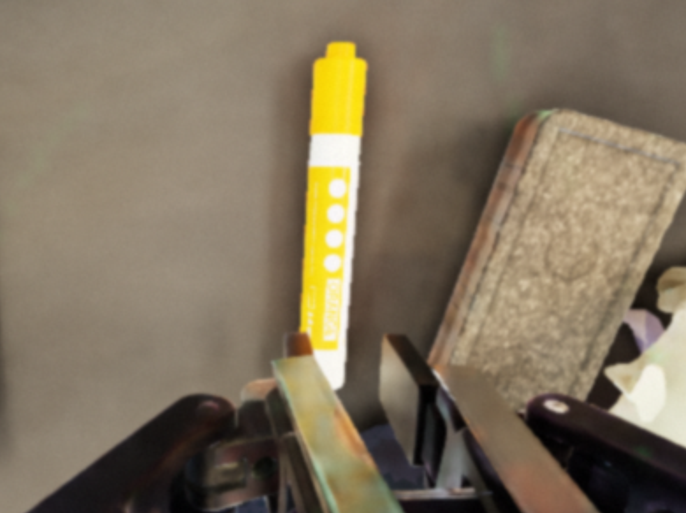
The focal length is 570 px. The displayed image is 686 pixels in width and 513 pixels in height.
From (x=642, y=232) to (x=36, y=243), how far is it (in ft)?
0.698

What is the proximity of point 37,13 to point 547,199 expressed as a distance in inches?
7.48

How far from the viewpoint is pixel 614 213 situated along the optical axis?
18.9 centimetres

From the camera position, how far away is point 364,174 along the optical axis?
0.216 metres

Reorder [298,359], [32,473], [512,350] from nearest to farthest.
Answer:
[298,359] < [512,350] < [32,473]

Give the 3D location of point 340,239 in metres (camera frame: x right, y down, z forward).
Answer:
(-0.002, -0.006, 0.201)

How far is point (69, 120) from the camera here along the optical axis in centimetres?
20.2

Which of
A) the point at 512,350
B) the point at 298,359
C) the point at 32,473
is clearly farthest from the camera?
the point at 32,473

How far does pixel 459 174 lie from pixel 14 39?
170 millimetres

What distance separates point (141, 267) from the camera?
8.44 inches

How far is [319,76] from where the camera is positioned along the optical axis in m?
0.193

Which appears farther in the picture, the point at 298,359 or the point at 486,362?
the point at 486,362

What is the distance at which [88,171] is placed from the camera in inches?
8.11

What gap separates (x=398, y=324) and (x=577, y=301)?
0.066 meters

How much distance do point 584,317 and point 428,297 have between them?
0.056 meters

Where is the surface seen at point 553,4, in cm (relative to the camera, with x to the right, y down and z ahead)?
(7.0, -8.5, 20.6)

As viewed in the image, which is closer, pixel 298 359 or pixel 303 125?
pixel 298 359

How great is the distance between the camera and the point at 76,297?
0.213 m

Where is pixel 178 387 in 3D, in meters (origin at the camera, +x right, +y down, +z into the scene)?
(-0.068, 0.054, 0.225)

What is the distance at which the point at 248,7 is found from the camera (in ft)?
0.665

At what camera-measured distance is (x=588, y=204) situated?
0.619ft

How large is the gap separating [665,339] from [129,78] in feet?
0.635
